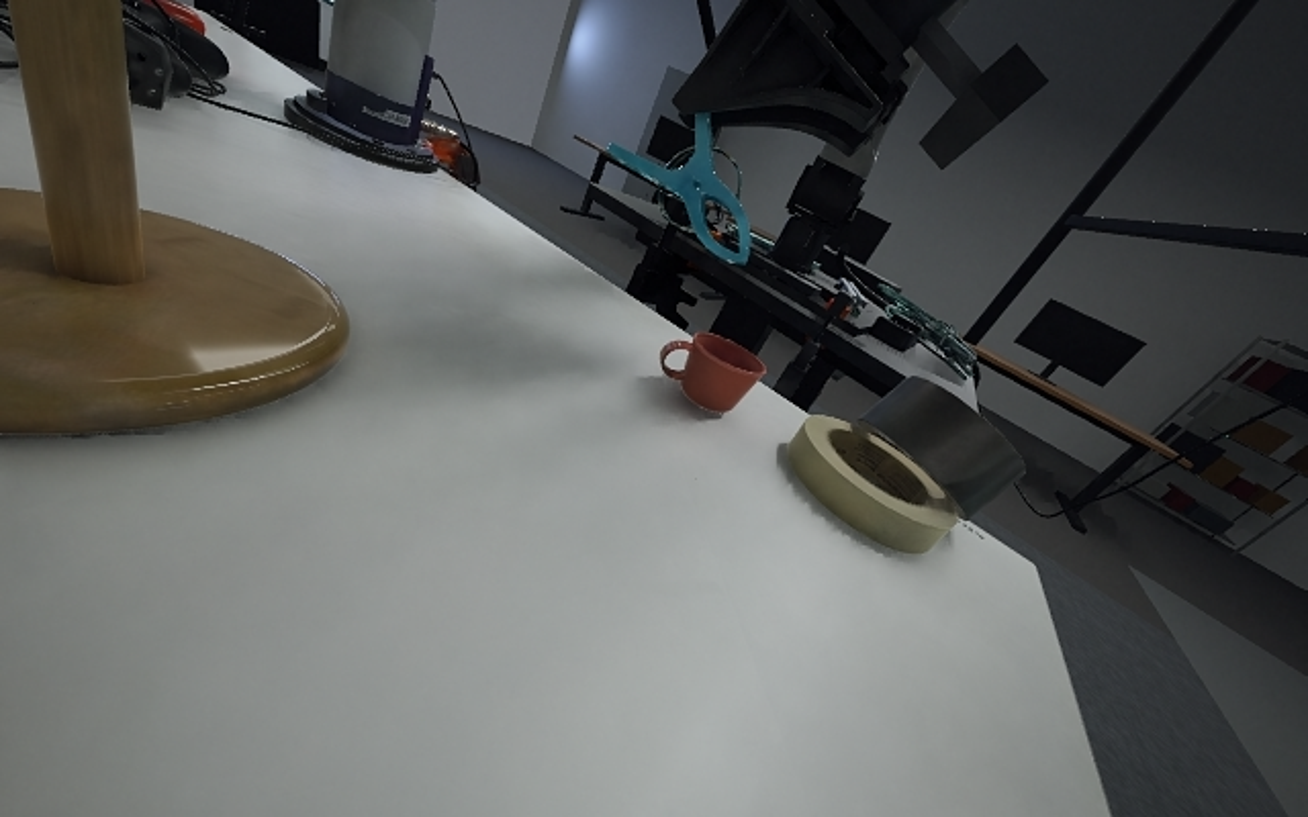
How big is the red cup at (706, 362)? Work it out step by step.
Actual span ≈ 5.7 cm
Edges: (685, 341), (742, 398)
Span in the image = √((742 - 685)² + (398 - 341)²) = 81 px
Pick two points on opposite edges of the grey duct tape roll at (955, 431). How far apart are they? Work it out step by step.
Actual span ≈ 5.0 cm
Edges: (922, 468), (974, 410)
Span in the image = √((974 - 922)² + (468 - 410)²) = 78 px
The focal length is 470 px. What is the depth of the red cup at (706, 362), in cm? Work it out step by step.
Depth = focal length × actual span / span in the image = 470 × 5.7 / 81 = 33.1 cm
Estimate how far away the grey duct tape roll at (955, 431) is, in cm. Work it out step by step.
Depth = focal length × actual span / span in the image = 470 × 5.0 / 78 = 30.1 cm
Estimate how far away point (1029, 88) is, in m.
0.234
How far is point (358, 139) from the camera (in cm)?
51.4
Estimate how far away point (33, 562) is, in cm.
11.2
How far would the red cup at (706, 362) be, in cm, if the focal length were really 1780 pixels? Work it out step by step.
Depth = focal length × actual span / span in the image = 1780 × 5.7 / 81 = 125.3 cm
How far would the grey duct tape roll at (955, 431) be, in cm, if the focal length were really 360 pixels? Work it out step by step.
Depth = focal length × actual span / span in the image = 360 × 5.0 / 78 = 23.1 cm
